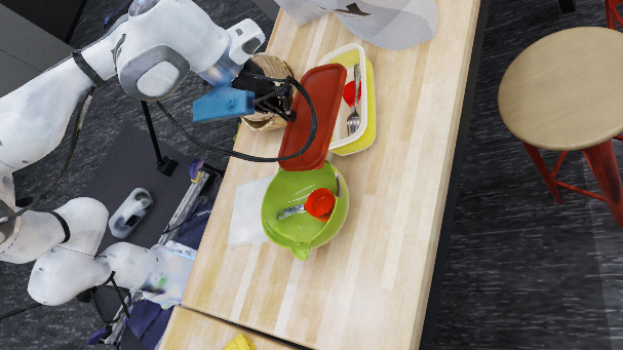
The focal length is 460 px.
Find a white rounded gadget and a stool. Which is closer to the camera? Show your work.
White rounded gadget: pixel (138, 204), depth ≈ 161.0 cm
Stool: pixel (601, 70), depth ≈ 106.9 cm
Comparison: 106.9 < 161.0
Closer to the camera: stool
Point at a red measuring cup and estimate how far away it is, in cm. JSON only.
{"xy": [318, 200], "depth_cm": 94.3}
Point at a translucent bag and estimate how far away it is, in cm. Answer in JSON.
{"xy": [409, 23], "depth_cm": 91.8}
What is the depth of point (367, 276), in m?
0.83
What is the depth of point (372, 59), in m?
1.05
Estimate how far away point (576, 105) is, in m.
1.07
